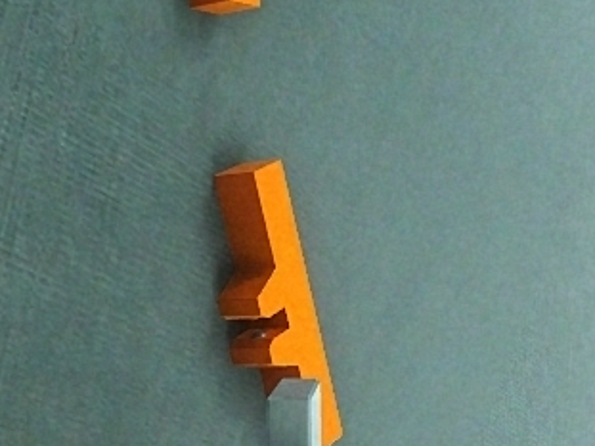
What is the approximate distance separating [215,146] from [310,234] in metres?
0.06

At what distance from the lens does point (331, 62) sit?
0.47m

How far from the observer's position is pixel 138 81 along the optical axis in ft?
1.25

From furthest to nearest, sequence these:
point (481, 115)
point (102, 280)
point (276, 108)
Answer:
1. point (481, 115)
2. point (276, 108)
3. point (102, 280)

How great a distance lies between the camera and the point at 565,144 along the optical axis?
0.65 m

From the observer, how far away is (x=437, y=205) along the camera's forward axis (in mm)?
532

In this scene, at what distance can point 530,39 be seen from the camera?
62.5 cm

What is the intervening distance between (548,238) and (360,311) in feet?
0.60

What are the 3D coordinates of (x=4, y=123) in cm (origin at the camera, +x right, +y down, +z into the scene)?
(-7.6, -2.6, 33.7)

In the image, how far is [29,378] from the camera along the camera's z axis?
13.28 inches

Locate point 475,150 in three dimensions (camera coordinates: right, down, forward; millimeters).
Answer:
(79, -32, 566)

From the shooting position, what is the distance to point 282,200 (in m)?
0.41

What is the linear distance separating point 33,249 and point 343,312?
154mm

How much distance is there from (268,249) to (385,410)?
0.11 meters

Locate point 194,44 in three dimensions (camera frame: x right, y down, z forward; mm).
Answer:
(-32, -55, 405)

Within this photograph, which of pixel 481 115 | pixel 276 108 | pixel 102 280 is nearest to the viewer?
pixel 102 280

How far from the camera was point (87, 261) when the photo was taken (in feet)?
1.18

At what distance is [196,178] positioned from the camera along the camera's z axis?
0.40 meters

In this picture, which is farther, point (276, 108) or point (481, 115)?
point (481, 115)

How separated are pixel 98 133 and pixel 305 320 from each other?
0.10 meters

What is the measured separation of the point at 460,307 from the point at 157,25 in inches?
8.33

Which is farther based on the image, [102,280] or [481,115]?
[481,115]
